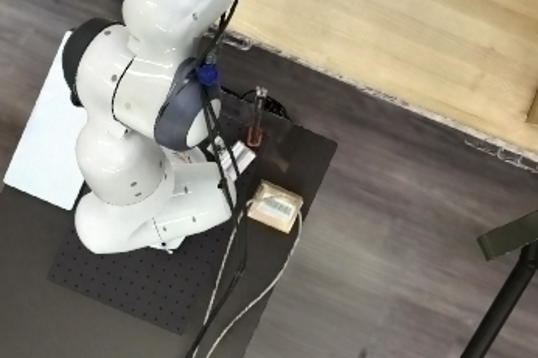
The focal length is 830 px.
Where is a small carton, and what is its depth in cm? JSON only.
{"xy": [268, 214], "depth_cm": 166.8}
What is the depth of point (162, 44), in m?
0.98
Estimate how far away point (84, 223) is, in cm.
126.6
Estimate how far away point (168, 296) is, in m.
1.71
